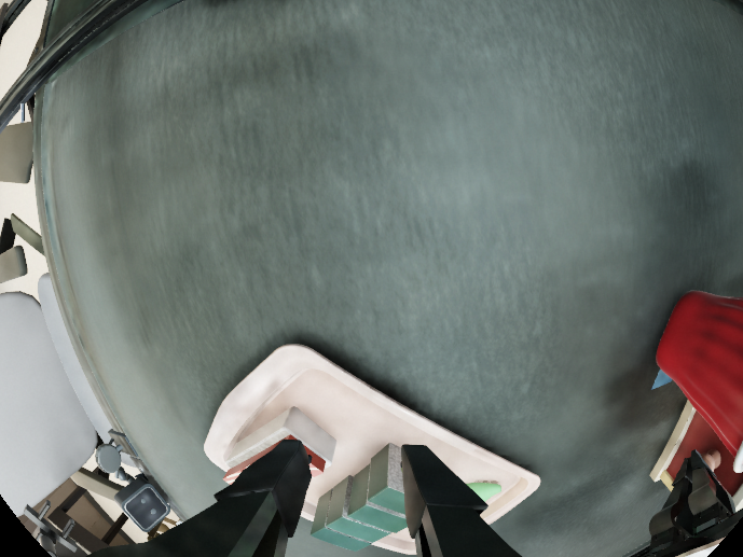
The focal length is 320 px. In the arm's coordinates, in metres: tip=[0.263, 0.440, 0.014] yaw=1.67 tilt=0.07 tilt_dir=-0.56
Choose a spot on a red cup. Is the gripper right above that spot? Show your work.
Red cup: pixel (712, 363)
Where the gripper would land: (372, 348)
Gap right in the picture ≈ 0.190 m
Gap up in the picture ≈ 0.000 m
Picture right, in the arm's axes = (cos(yaw), sin(yaw)) = (cos(1.67), sin(1.67)) = (-0.099, 0.995)
Picture up, in the arm's axes = (-sin(yaw), cos(yaw)) = (-0.995, -0.099)
Move = gap right × picture right + gap up × picture up = 0.190 × (-0.099, 0.995) + 0.000 × (-0.995, -0.099) = (-0.019, 0.189) m
Target = tip + move = (0.263, 0.440) + (-0.019, 0.189) = (0.244, 0.629) m
Distance to move = √((-0.019)² + 0.189²) = 0.190 m
Lined up (within 0.02 m)? 0.190 ≥ 0.02, so no
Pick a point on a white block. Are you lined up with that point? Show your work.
White block: pixel (299, 426)
Where the gripper would land: (372, 348)
Gap right in the picture ≈ -0.040 m
Gap up in the picture ≈ -0.047 m
Picture right, in the arm's axes = (cos(yaw), sin(yaw)) = (cos(1.67), sin(1.67)) = (-0.099, 0.995)
Picture up, in the arm's axes = (-sin(yaw), cos(yaw)) = (-0.995, -0.099)
Move = gap right × picture right + gap up × picture up = -0.040 × (-0.099, 0.995) + (-0.047) × (-0.995, -0.099) = (0.051, -0.035) m
Target = tip + move = (0.263, 0.440) + (0.051, -0.035) = (0.314, 0.405) m
Distance to move = √(0.051² + (-0.035)²) = 0.062 m
Lined up (within 0.02 m)? 0.062 ≥ 0.02, so no
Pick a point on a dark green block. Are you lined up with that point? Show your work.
Dark green block: pixel (324, 530)
Where the gripper would land: (372, 348)
Gap right in the picture ≈ -0.029 m
Gap up in the picture ≈ -0.129 m
Picture right, in the arm's axes = (cos(yaw), sin(yaw)) = (cos(1.67), sin(1.67)) = (-0.099, 0.995)
Picture up, in the arm's axes = (-sin(yaw), cos(yaw)) = (-0.995, -0.099)
Move = gap right × picture right + gap up × picture up = -0.029 × (-0.099, 0.995) + (-0.129) × (-0.995, -0.099) = (0.131, -0.016) m
Target = tip + move = (0.263, 0.440) + (0.131, -0.016) = (0.394, 0.424) m
Distance to move = √(0.131² + (-0.016)²) = 0.132 m
Lined up (within 0.02 m)? 0.132 ≥ 0.02, so no
